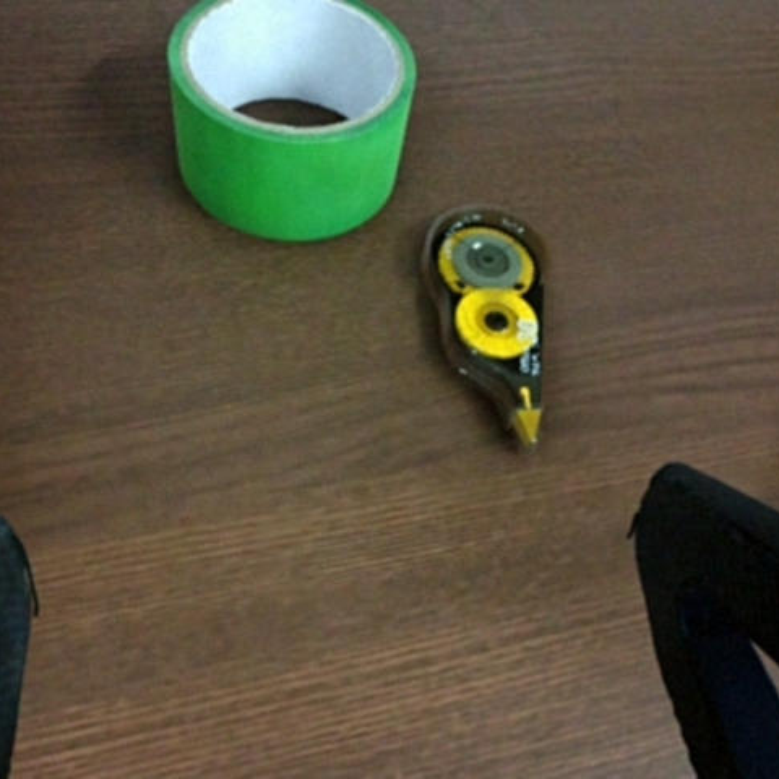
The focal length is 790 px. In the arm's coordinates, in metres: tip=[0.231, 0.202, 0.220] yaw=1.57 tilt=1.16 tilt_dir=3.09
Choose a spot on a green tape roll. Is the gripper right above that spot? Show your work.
Green tape roll: pixel (320, 47)
Going straight down, the gripper lands at: (288, 720)
Error right in the picture ~ 0.022 m
Error up in the picture ~ 0.253 m
Picture right, in the arm's axes = (cos(yaw), sin(yaw)) = (cos(1.57), sin(1.57)) = (0.001, 1.000)
Picture up, in the arm's axes = (-sin(yaw), cos(yaw)) = (-1.000, 0.001)
Move = error right * picture right + error up * picture up = 0.022 * (0.001, 1.000) + 0.253 * (-1.000, 0.001) = (-0.253, 0.022) m
New position = tip + move = (0.231, 0.202) + (-0.253, 0.022) = (-0.022, 0.224) m
Length of the move = sqrt((-0.253)**2 + 0.022**2) = 0.254 m
Lined up (within 0.02 m)? 0.254 >= 0.02, so no
